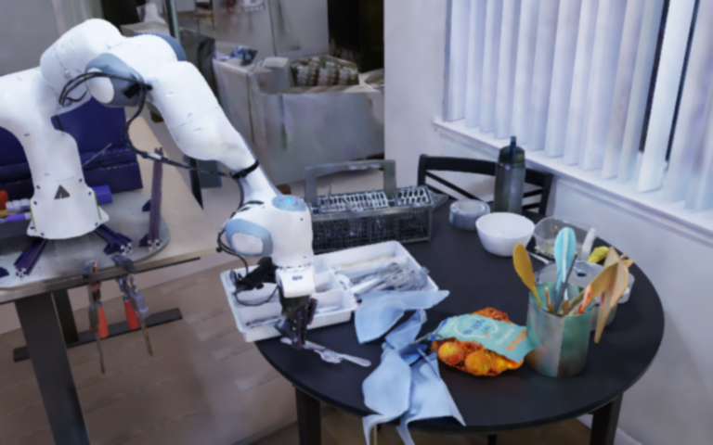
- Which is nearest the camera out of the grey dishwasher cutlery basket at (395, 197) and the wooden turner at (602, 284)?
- The wooden turner
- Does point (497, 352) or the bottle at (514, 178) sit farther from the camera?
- The bottle at (514, 178)
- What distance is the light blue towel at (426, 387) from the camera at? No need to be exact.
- 5 ft
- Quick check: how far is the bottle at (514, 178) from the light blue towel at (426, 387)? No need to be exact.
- 3 ft
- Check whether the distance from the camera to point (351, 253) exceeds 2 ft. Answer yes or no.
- Yes
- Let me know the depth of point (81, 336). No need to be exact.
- 9 ft
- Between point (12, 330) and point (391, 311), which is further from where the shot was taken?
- Point (12, 330)
